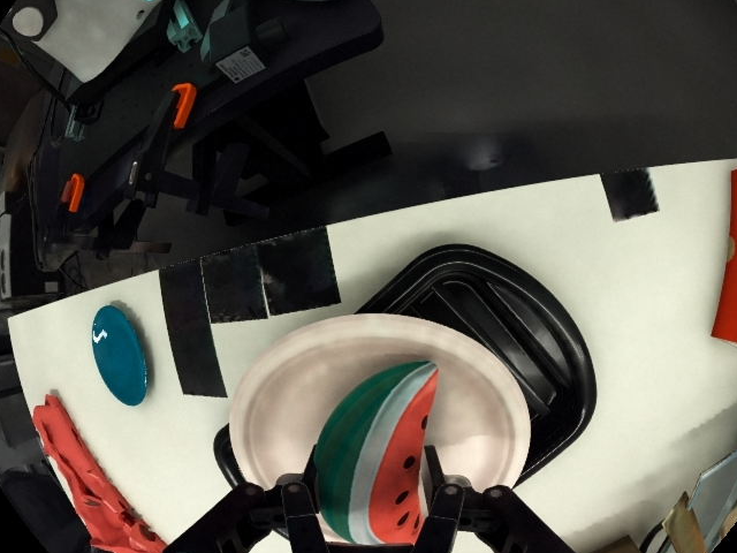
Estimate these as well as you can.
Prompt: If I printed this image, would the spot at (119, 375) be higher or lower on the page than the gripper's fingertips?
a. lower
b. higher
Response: b

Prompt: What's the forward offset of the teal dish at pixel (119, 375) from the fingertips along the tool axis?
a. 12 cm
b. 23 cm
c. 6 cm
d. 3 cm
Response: c

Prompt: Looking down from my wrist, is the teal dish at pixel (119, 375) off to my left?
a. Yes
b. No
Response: a

